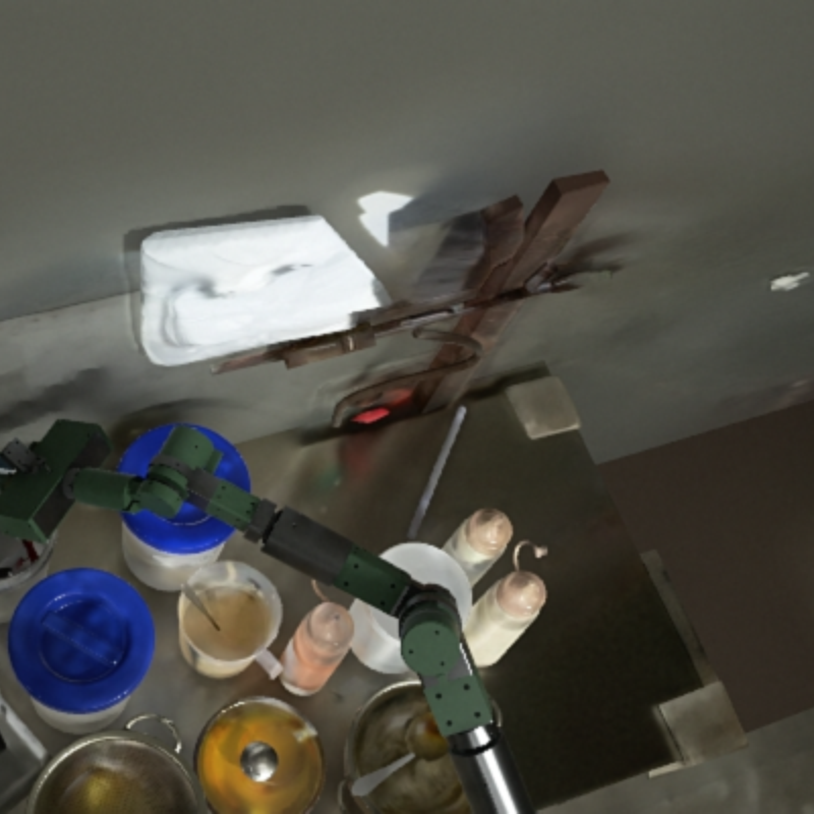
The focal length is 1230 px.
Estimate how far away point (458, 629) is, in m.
1.338
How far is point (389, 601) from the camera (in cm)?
137.9
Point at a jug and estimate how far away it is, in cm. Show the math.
Pixel: (222, 589)
Endpoints: (229, 560), (229, 677)
Size in the image = 677 - 560 = 117 px
Physical size ≈ 17.0 cm
Depth = focal length × physical size / size in the image = 1230 × 17.0 / 117 = 178.7 cm
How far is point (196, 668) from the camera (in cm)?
174.2
